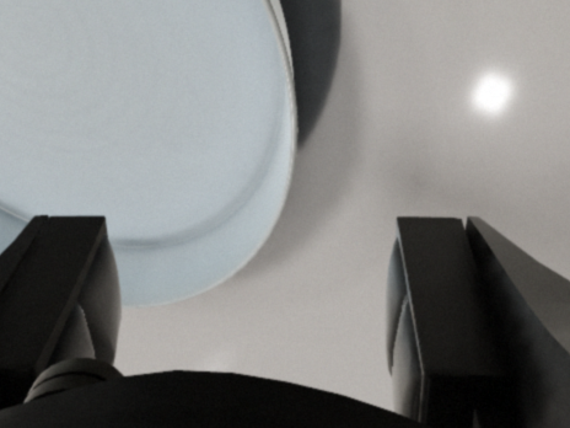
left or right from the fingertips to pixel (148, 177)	Left
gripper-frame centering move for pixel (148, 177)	40 mm left and 27 mm down
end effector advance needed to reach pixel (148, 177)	109 mm
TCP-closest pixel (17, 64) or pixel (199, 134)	Pixel (199, 134)
